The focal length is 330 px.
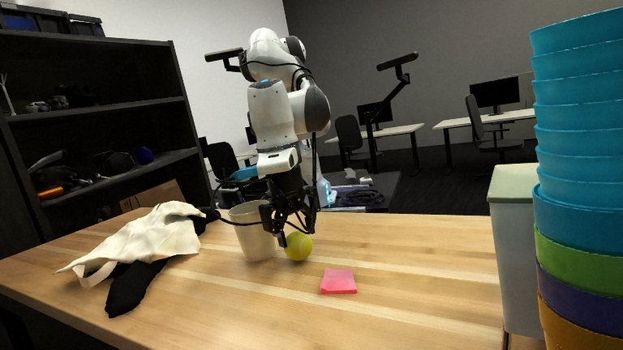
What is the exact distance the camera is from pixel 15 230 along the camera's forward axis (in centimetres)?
141.1

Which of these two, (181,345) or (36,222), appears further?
(36,222)

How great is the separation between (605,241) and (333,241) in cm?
61.5

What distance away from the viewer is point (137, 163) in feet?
7.271

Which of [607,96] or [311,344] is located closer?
[607,96]

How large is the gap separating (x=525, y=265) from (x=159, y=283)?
2.339 ft

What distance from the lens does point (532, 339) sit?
40.7 centimetres

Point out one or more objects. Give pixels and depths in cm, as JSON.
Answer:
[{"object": "white cloth", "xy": [171, 230], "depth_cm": 88.4}, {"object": "green cup", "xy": [560, 264], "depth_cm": 22.9}, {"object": "blue cup", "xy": [549, 224], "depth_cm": 23.1}, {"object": "purple cup", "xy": [569, 300], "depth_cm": 22.9}]

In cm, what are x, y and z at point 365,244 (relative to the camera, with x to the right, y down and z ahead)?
(12.2, 15.7, 74.9)

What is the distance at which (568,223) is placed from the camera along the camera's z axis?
217mm

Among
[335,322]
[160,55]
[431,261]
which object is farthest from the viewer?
[160,55]

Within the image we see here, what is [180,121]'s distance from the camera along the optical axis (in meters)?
2.251

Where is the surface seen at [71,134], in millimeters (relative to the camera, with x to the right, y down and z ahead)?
(-1447, -242, 1998)

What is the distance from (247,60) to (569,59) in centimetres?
80.2

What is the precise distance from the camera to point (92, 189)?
169.4cm

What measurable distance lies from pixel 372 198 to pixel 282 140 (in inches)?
28.33

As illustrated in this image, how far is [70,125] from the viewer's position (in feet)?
6.540

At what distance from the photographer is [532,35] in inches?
8.65
